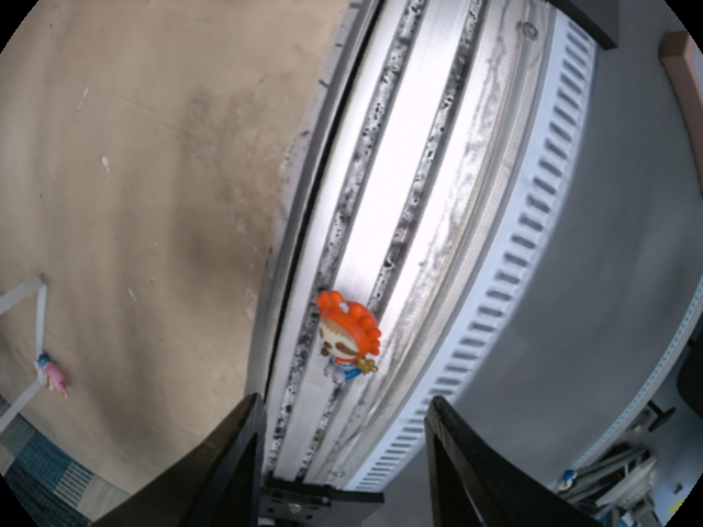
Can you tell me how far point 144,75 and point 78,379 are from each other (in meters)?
0.275

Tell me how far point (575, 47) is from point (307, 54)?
15.4 cm

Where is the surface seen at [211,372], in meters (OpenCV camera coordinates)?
(-0.091, 0.071, 0.159)

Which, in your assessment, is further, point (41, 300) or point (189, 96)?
point (41, 300)

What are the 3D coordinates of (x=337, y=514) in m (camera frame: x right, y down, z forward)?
(-0.015, 0.278, 0.225)

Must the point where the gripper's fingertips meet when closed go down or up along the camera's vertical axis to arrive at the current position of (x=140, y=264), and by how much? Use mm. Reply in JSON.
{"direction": "up", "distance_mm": 54}

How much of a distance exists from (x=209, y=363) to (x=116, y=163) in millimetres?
133

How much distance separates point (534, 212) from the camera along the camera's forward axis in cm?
12.8

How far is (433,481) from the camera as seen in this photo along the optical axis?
2.96 inches

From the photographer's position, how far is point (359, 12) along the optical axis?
0.304 feet

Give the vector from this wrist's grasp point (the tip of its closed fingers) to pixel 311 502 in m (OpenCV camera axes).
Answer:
(-0.036, 0.165, 0.099)

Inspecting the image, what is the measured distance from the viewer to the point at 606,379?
0.191m

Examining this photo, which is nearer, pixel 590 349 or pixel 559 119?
pixel 559 119

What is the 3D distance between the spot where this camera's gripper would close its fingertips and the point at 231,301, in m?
0.087

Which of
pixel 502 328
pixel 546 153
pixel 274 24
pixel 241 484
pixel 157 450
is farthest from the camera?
pixel 157 450

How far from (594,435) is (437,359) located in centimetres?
36.2

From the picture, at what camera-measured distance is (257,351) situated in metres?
0.153

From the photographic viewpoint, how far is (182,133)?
108 millimetres

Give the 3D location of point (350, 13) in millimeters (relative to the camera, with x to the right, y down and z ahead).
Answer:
(0, -113, 93)

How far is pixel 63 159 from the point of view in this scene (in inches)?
4.01

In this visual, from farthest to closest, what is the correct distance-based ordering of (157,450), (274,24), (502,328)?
(157,450), (502,328), (274,24)

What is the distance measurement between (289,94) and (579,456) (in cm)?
56.0

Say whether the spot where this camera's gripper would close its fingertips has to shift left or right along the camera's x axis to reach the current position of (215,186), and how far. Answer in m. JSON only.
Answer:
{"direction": "left", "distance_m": 0.063}

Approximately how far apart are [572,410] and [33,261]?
20.46 inches

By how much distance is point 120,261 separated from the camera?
0.129 m

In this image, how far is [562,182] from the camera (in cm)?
12.2

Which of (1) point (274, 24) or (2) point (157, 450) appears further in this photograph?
(2) point (157, 450)
